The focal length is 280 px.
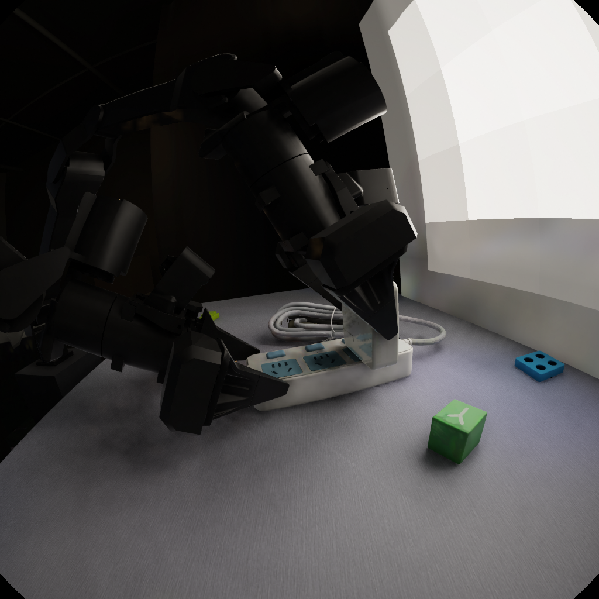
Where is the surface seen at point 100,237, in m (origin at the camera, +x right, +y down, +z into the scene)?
(-0.157, -0.049, 0.178)

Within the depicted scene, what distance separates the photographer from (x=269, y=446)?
19.2 cm

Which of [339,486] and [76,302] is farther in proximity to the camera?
[76,302]

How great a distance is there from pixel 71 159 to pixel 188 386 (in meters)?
0.328

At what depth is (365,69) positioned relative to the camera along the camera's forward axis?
147 mm

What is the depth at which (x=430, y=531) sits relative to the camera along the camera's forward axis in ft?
0.327

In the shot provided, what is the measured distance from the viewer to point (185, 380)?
0.480ft

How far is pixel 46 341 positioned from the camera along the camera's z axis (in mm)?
160

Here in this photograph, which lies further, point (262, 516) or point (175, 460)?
point (175, 460)

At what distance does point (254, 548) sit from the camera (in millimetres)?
105

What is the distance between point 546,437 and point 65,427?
43.4 cm

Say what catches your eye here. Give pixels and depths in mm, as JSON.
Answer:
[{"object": "green cube", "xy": [468, 420], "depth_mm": 146}, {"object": "grey power strip cable", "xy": [400, 318], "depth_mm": 368}, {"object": "blue brick plate", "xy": [547, 366], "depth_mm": 203}]

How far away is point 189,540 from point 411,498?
130 millimetres

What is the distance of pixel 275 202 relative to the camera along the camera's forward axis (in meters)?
0.200

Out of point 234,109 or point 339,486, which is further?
point 234,109

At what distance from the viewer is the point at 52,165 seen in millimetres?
230

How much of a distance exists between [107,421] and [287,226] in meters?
0.259

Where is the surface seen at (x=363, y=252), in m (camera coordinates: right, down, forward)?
(0.034, -0.025, 0.144)
